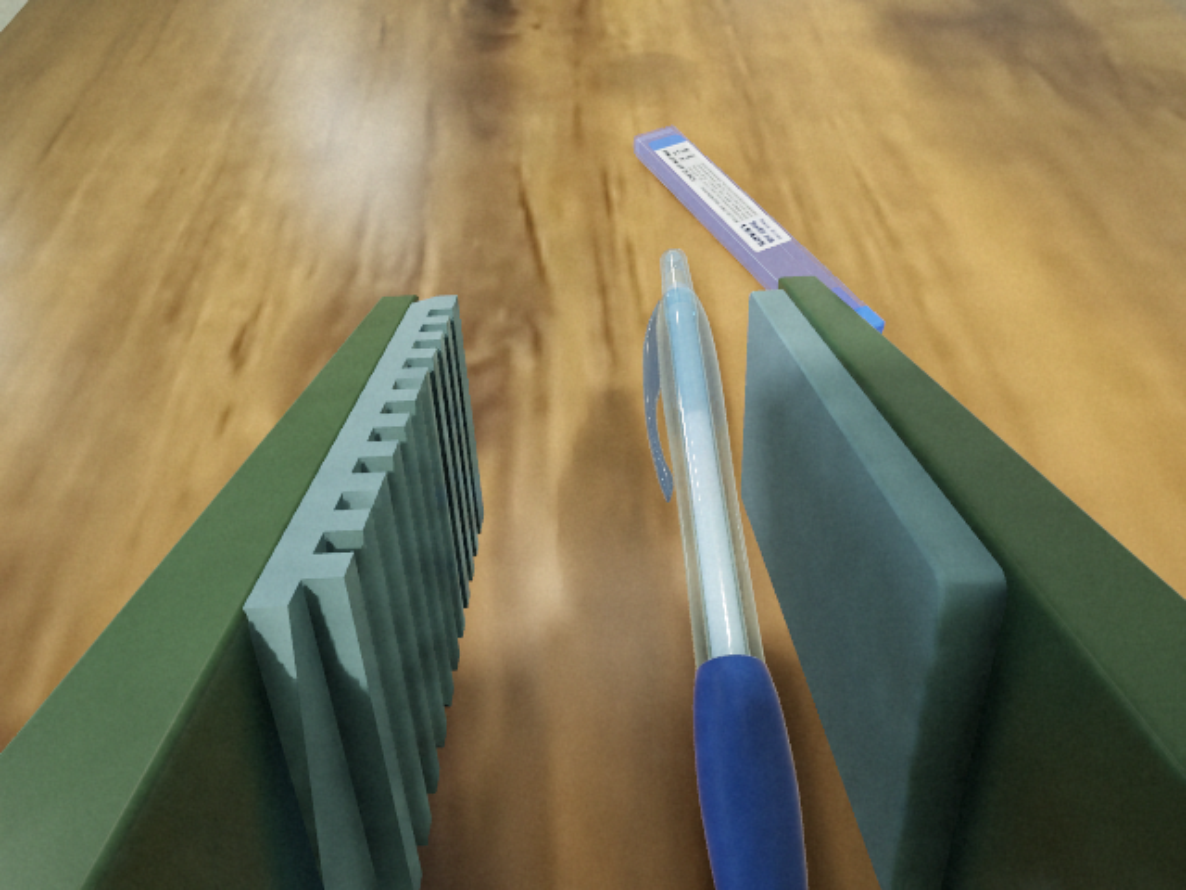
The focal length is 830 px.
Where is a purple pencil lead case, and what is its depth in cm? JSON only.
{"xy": [712, 190], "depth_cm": 17.5}
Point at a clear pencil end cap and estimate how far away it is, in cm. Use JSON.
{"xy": [677, 258], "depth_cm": 15.7}
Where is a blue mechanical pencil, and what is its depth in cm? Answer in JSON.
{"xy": [745, 781], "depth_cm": 9.3}
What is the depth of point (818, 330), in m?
0.066
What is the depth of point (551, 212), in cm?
18.1
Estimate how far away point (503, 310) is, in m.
0.162
